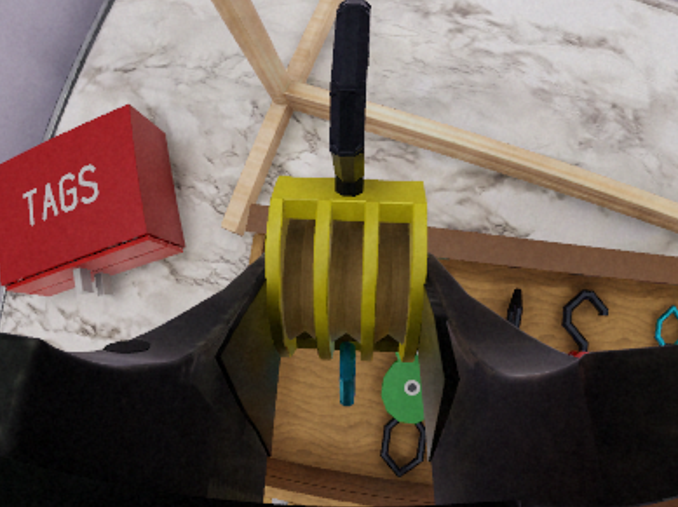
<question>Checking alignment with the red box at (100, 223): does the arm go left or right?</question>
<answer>left</answer>
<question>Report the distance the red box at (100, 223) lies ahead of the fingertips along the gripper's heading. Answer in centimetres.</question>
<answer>about 14.3 cm</answer>
